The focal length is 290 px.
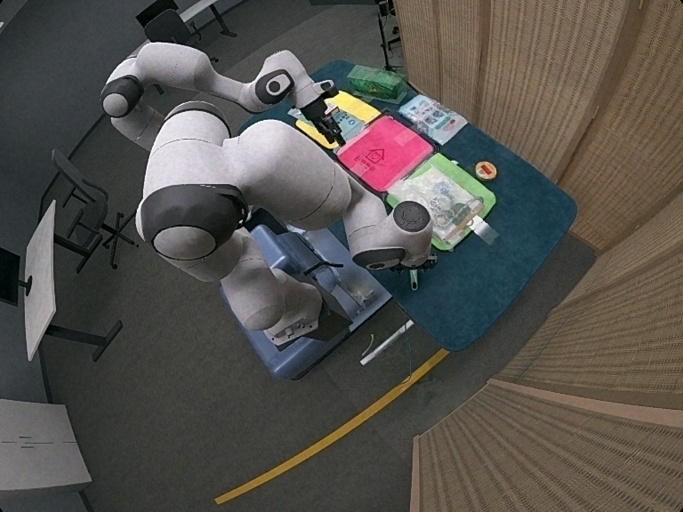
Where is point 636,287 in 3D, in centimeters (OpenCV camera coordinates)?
(87.4, 9.4, 54.8)

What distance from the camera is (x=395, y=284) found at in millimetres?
866

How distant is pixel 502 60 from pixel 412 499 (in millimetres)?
1502

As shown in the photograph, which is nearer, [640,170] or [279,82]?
[279,82]

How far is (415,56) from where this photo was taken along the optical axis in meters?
1.607

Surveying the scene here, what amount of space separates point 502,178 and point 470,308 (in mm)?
478

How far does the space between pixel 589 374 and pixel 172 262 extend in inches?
36.24

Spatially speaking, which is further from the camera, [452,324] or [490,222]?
[490,222]

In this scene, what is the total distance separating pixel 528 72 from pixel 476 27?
0.859ft

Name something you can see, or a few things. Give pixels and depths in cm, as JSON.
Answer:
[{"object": "clear bag", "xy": [454, 205], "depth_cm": 85.7}, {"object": "yellow cloth", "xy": [364, 109], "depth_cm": 114.1}, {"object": "pink mat", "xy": [386, 153], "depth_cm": 103.3}]

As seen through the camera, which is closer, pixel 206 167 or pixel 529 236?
pixel 206 167

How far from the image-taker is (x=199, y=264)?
0.411 meters

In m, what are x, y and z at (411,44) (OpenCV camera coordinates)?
(0.463, -1.407, 1.550)

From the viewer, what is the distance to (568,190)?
3.700 ft

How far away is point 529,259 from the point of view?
78.3 centimetres

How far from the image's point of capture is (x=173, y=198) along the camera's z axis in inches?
9.41

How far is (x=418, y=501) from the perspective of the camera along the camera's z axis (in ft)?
1.865

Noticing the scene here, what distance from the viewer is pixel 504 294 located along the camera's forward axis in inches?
30.35
